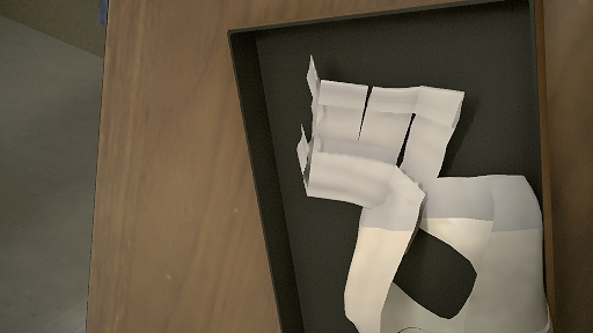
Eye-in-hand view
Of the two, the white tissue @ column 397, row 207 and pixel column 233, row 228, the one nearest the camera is the white tissue @ column 397, row 207.
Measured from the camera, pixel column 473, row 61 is 222 mm away.
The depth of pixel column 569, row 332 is 241 mm.
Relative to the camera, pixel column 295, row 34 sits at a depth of 250 mm.
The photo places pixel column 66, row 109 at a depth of 1218 mm.
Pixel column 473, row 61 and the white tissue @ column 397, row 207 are 61 mm apart.
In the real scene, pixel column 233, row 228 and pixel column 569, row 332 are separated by 152 mm, point to point.
